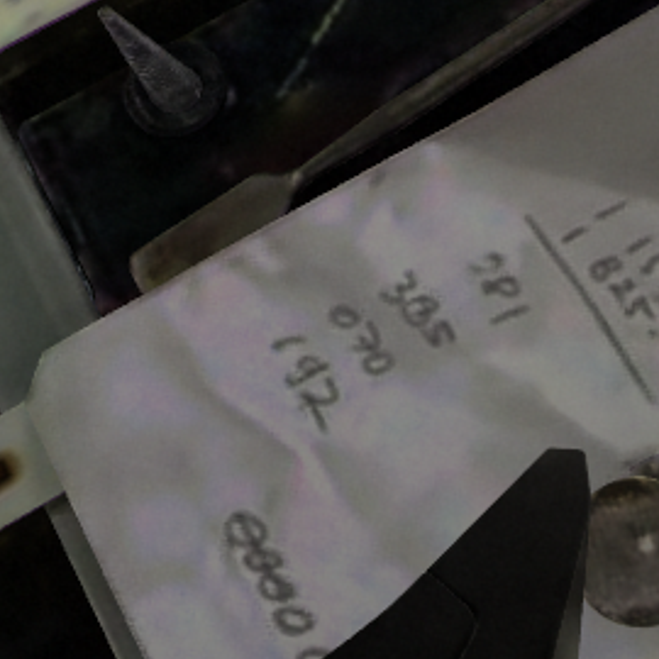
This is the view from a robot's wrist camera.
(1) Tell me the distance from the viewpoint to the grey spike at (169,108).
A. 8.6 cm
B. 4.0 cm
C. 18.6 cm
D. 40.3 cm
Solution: C.
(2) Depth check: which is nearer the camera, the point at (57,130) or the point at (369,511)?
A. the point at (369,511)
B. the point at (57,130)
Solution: A.
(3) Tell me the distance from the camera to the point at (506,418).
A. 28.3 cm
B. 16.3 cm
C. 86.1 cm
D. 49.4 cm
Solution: B.
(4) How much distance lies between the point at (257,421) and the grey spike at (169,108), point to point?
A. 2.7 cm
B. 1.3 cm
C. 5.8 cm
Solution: C.
